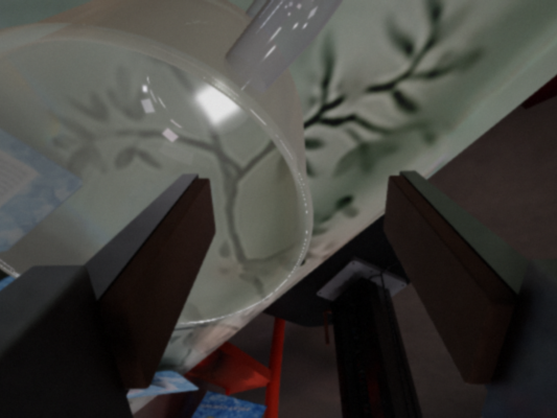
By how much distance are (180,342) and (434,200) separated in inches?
11.50

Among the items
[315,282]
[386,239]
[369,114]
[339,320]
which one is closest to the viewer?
[369,114]

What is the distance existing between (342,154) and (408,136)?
0.034 metres

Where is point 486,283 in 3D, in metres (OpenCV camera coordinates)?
(0.026, 0.009, 0.041)

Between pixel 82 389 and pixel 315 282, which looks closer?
pixel 82 389

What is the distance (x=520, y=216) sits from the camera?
45.88 inches

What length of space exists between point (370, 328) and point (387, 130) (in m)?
0.670

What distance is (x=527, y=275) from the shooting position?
0.037 m

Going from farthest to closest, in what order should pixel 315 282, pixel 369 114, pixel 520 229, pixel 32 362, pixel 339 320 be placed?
pixel 520 229 → pixel 315 282 → pixel 339 320 → pixel 369 114 → pixel 32 362

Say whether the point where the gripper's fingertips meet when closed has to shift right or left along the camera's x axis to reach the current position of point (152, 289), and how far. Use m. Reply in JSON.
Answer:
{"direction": "left", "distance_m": 0.023}

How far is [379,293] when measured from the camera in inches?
34.92

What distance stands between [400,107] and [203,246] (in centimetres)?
12.6

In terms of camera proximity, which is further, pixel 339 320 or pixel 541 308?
pixel 339 320

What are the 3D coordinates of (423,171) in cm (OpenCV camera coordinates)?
(8.0, -2.0, 18.3)

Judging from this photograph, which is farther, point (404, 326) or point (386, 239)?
point (404, 326)

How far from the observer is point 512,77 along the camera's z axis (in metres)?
0.149

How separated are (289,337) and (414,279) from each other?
1.767 metres

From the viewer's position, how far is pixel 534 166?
3.387 ft

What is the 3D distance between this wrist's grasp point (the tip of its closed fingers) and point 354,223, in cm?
13.0

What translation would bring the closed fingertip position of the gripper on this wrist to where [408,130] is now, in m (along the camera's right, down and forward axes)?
(0.060, -0.038, 0.082)

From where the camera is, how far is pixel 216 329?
0.290m

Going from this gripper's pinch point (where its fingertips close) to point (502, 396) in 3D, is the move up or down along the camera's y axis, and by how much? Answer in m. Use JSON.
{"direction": "down", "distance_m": 0.025}

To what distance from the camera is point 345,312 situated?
0.902 metres

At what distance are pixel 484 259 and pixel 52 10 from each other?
0.174 m

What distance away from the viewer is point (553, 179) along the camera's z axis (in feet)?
3.478

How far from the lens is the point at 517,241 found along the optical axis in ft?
4.083

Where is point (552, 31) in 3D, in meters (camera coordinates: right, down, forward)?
(0.114, -0.074, 0.136)
